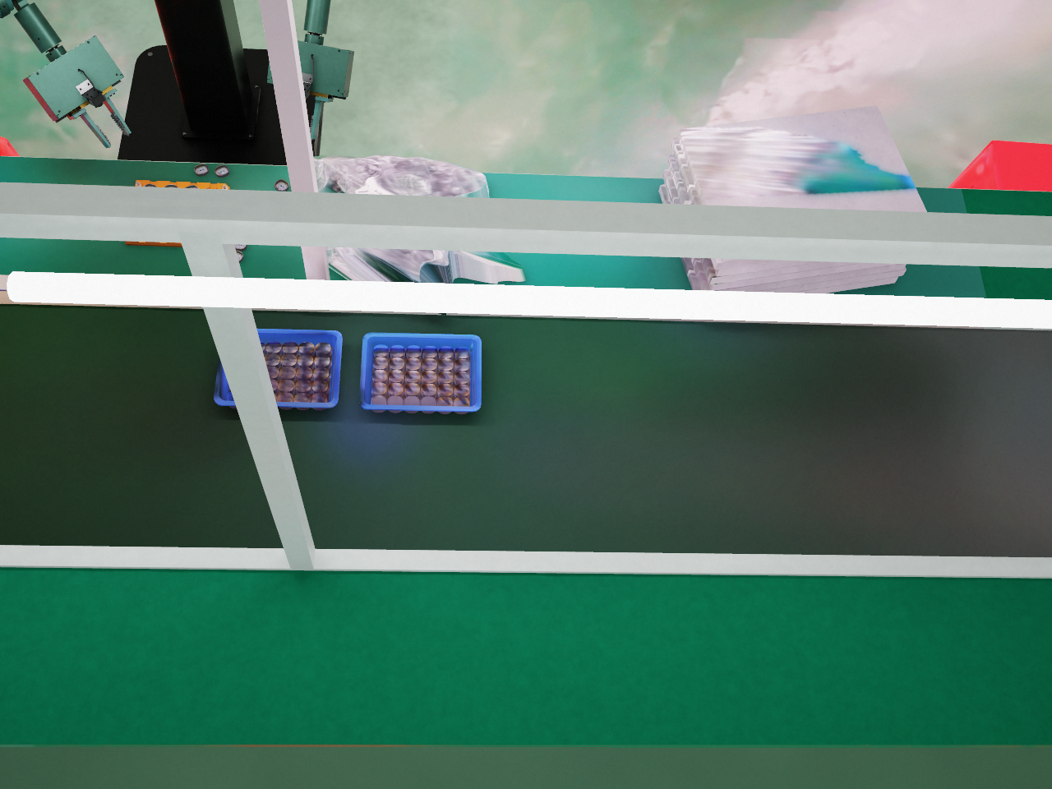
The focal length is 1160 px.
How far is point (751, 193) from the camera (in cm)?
220.3
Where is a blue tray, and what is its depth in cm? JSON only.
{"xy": [453, 343], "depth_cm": 225.0}
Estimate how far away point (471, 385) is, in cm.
223.3
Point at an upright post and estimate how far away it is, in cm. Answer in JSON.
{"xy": [292, 87], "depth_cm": 172.3}
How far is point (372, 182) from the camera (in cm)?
231.1
